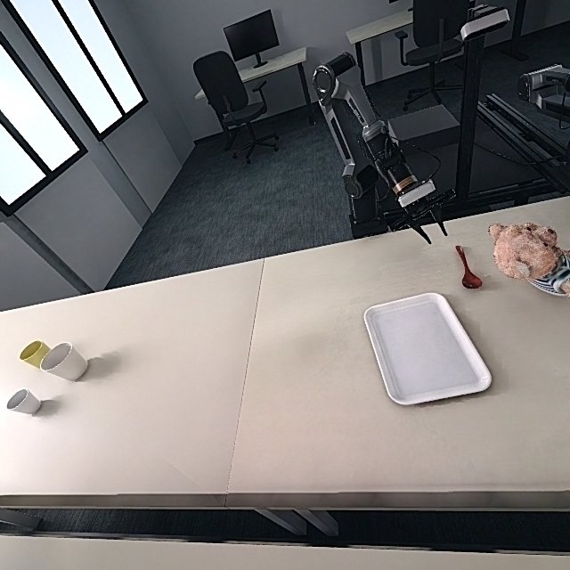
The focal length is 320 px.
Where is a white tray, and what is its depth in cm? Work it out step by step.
Pixel: (443, 369)
Opposite edges: (378, 364), (467, 335)
Apparent span = √((467 − 378)² + (364 − 335)²) = 94 px
Real span ≈ 19.6 cm
Depth = focal length × real span ÷ apparent span = 320 × 19.6 ÷ 94 = 66.7 cm
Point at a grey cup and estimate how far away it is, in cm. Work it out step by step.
Pixel: (24, 400)
Opposite edges: (13, 395), (32, 413)
Apparent span = √((32 − 13)² + (413 − 395)²) = 26 px
Real span ≈ 7.6 cm
Depth = focal length × real span ÷ apparent span = 320 × 7.6 ÷ 26 = 93.5 cm
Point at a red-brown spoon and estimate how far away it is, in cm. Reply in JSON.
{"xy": [476, 282], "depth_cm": 76.1}
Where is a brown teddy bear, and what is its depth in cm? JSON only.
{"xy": [532, 249], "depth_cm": 58.8}
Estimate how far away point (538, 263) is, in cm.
58.7
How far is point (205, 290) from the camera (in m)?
1.076
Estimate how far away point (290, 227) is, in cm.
256.5
